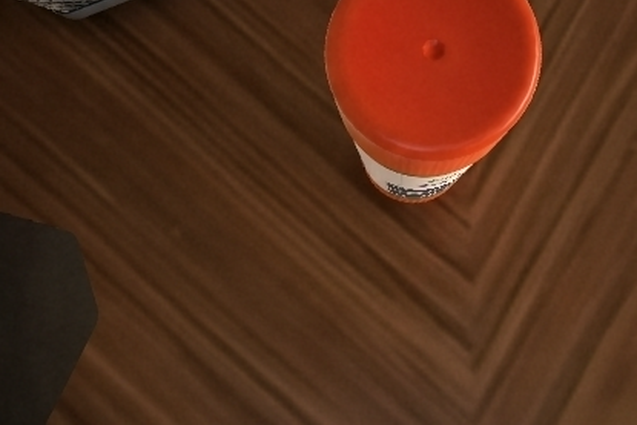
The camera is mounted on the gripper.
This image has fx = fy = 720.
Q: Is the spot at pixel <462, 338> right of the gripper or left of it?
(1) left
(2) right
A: 2
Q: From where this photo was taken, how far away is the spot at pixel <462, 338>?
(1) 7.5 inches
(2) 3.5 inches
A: 1
